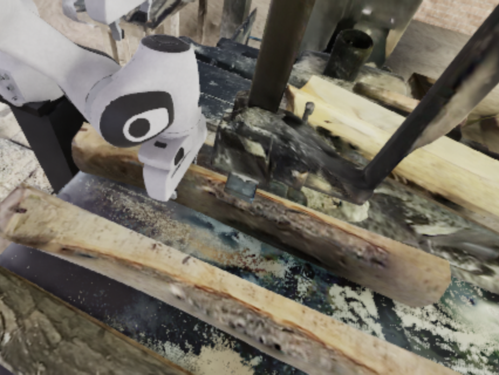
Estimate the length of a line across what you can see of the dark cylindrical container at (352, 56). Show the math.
True size ≈ 11.2 cm
Opposite edges: (332, 49), (365, 61)
Size in the image = sqrt((365 - 332)^2 + (61 - 49)^2) = 35 px
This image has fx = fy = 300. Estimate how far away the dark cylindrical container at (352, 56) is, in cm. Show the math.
Distance = focal length * true size / size in the image = 300 * 11.2 / 35 = 96.0 cm
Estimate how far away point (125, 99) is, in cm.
38.6
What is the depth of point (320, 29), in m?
1.29
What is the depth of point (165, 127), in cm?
43.9
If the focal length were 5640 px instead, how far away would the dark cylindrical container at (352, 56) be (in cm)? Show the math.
Distance = focal length * true size / size in the image = 5640 * 11.2 / 35 = 1804.8 cm
